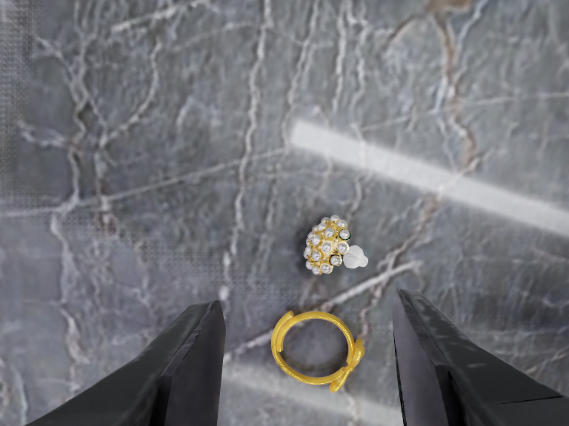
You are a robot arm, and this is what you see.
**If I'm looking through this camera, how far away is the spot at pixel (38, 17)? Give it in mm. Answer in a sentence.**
In camera coordinates, the spot at pixel (38, 17) has a depth of 159 millimeters.

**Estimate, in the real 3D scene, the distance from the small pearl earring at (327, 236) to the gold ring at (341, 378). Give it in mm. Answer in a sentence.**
The straight-line distance between the small pearl earring at (327, 236) and the gold ring at (341, 378) is 42 millimeters.

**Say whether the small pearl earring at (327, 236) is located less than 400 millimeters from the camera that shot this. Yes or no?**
Yes.

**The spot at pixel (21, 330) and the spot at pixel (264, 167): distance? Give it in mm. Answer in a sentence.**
The spot at pixel (21, 330) and the spot at pixel (264, 167) are 81 millimeters apart.

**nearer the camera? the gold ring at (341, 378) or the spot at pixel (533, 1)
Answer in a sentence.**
In the comparison between the gold ring at (341, 378) and the spot at pixel (533, 1), the closer to the camera is the spot at pixel (533, 1).

